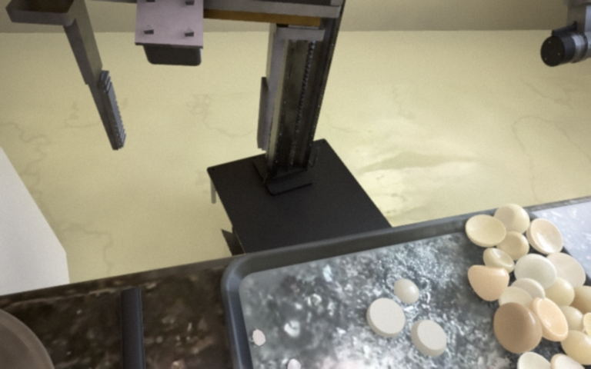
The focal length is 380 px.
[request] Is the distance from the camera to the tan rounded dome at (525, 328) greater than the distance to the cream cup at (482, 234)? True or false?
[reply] false
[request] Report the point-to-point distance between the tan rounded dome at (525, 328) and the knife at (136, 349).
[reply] ~37.7 centimetres
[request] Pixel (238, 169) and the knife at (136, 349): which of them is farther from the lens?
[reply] pixel (238, 169)
